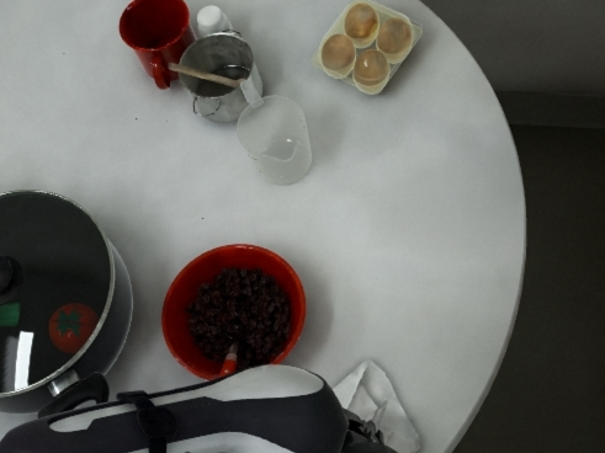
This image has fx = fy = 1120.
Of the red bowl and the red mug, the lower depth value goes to the red bowl.
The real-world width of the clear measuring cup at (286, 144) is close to 0.08 meters.
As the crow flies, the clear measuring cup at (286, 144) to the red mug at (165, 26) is 0.25 meters.
